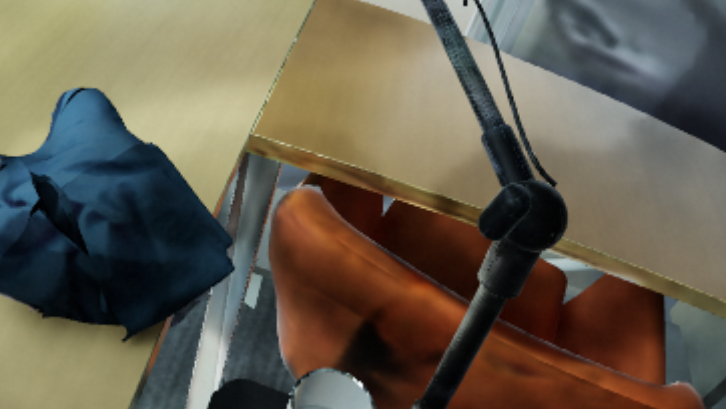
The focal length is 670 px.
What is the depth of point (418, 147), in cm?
82.9
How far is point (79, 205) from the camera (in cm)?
47.7
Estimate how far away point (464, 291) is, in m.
1.12
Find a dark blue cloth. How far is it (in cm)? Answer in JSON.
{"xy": [97, 255], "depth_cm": 49.4}
